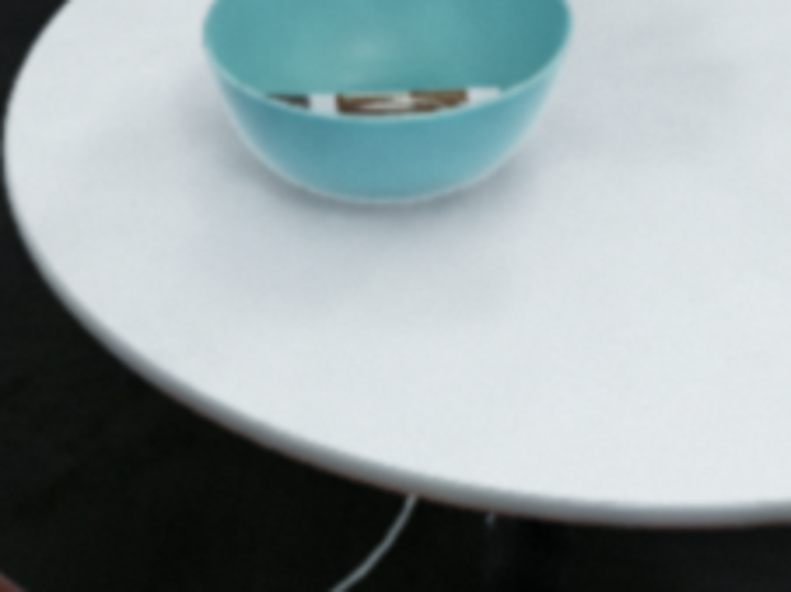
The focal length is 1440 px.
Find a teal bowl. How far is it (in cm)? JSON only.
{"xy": [316, 5], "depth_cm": 74.6}
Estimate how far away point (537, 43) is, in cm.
70.0
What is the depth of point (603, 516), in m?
0.534
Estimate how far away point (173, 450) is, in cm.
155.4
